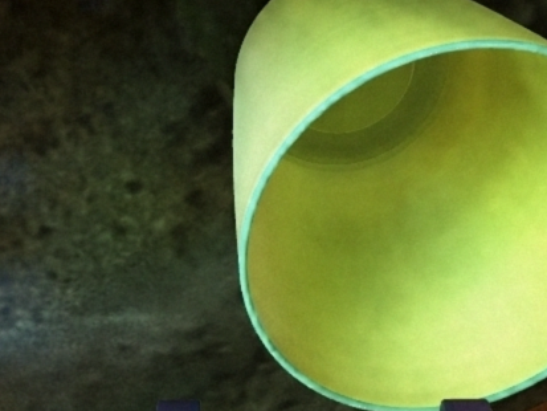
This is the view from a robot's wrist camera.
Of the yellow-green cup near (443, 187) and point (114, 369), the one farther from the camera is point (114, 369).
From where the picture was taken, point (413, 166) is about 24.5 cm away.
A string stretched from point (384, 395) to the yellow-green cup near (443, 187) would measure 6.5 cm.
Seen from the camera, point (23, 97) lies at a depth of 23.0 cm.
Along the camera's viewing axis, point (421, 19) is 16.2 cm out.
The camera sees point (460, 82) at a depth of 24.0 cm.
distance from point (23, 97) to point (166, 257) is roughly 6.0 cm
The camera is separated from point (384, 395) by 18.8 cm.
